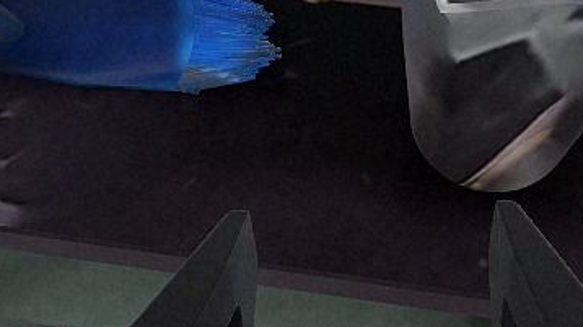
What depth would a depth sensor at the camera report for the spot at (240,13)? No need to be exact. 0.34 m
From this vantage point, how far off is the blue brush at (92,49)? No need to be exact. 0.35 m
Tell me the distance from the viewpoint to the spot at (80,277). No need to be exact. 0.95 m
